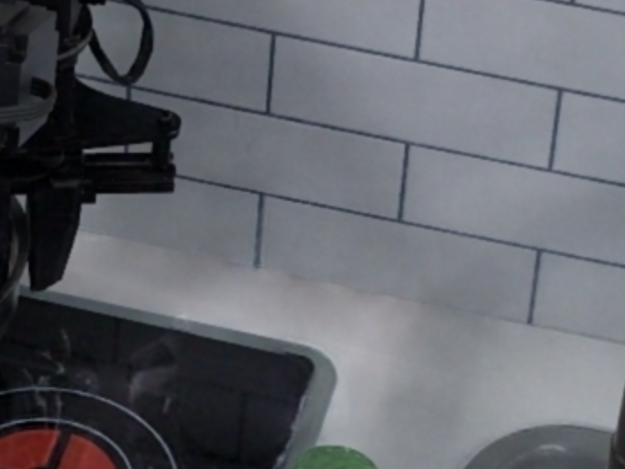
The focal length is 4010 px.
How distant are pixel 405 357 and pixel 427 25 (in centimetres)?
13.0

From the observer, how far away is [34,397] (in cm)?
137.8

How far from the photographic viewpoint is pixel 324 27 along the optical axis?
135.8 centimetres

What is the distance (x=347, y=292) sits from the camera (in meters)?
1.433

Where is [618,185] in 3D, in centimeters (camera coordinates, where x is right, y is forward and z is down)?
(10.5, 137.4, -1.7)

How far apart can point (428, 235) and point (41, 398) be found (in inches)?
5.85

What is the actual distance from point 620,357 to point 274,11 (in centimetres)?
18.0

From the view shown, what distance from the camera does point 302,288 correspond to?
1.433 m

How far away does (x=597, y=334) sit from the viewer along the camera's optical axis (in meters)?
1.423

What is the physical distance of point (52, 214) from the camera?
4.385ft

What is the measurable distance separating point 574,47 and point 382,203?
0.105 metres

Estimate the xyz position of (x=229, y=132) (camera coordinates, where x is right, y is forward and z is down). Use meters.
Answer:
(-0.029, 1.400, -0.036)

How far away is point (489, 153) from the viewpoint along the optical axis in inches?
54.27

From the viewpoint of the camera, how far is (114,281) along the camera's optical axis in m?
1.429

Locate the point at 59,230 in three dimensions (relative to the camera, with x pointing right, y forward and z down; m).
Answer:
(-0.085, 1.341, -0.001)

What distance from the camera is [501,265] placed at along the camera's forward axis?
1.411 metres

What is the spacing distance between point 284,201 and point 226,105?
0.149ft

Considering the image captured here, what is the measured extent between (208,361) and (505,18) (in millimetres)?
164
